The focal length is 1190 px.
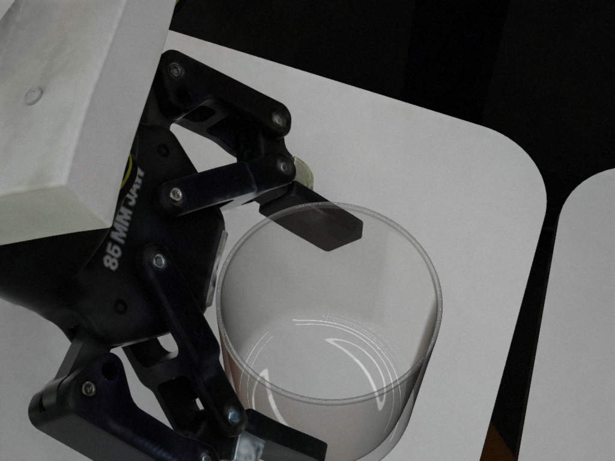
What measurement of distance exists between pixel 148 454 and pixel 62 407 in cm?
3.1

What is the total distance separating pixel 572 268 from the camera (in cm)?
53.6

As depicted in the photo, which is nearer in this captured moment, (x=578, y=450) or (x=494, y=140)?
(x=578, y=450)

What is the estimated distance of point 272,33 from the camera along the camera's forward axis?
141.1 cm

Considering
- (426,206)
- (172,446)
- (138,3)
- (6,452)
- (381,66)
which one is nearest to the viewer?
(138,3)

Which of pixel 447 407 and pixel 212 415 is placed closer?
pixel 212 415

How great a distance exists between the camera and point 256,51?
1.396 meters

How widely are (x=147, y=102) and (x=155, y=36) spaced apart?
11.7cm

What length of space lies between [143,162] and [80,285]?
0.175 feet

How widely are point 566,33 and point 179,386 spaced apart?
1110 mm

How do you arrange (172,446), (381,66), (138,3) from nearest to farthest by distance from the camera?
(138,3)
(172,446)
(381,66)

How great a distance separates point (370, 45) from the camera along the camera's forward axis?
1406 mm

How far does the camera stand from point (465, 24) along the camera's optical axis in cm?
96.4

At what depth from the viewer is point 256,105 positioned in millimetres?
444

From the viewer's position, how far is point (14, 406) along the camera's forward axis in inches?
19.54

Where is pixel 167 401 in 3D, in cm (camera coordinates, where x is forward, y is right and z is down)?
(40.6, -4.8, 5.8)

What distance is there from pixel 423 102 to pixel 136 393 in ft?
2.018

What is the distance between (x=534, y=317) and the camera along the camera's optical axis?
1.229 m

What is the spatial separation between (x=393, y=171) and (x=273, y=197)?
4.80 inches

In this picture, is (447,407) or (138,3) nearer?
(138,3)

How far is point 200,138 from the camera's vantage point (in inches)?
22.37

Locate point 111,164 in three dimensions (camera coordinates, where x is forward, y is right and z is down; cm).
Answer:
(28.6, -4.7, -1.6)

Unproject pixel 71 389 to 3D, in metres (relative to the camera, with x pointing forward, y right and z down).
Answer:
(0.357, -0.071, 0.048)
